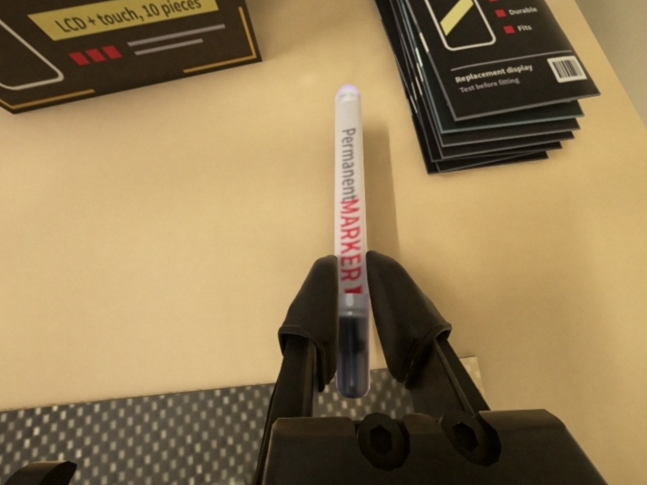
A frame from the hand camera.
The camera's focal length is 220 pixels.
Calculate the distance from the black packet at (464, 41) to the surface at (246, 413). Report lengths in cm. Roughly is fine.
23 centimeters

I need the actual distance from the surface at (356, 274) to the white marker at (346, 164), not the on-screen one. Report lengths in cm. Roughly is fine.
6 centimeters

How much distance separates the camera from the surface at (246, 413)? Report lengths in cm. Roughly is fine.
11 centimeters

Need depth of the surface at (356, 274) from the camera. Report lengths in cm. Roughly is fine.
9 centimeters

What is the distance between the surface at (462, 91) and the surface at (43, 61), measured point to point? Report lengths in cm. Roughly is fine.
25 centimeters

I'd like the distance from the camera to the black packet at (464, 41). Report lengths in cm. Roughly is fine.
12 centimeters

